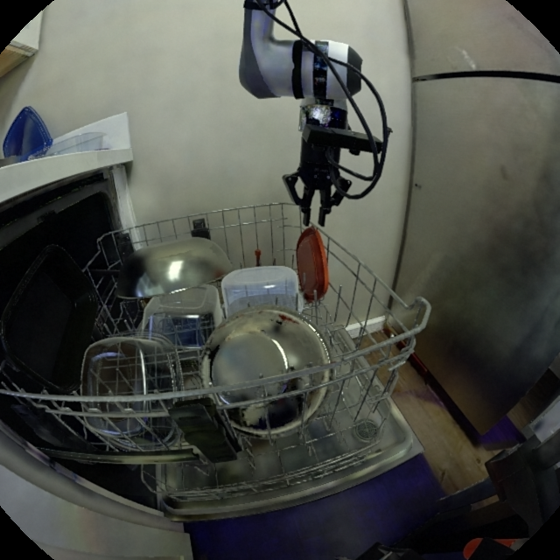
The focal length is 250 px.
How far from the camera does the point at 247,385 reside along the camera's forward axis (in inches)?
6.82

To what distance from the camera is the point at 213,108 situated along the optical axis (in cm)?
55.6

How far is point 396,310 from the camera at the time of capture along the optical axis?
1034mm

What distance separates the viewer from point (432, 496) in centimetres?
46.8

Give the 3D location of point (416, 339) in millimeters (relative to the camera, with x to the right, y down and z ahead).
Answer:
(571, 248, 913)

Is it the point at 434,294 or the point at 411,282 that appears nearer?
the point at 434,294

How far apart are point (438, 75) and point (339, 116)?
58.3 cm

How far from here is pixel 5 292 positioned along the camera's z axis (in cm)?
49.2

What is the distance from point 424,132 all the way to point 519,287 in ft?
1.890

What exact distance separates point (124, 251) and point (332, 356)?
56.2 cm

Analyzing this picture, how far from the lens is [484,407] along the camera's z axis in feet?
1.803

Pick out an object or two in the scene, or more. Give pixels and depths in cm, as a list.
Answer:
- black container (65, 311): 32.0 cm

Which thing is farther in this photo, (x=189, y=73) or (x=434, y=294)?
(x=434, y=294)

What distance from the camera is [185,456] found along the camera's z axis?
195 millimetres

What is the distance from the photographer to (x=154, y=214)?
66.5cm

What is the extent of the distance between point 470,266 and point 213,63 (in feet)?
3.122

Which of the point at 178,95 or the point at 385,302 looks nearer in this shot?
the point at 178,95

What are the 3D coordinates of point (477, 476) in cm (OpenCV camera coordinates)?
(69.0, 68.6, 46.8)
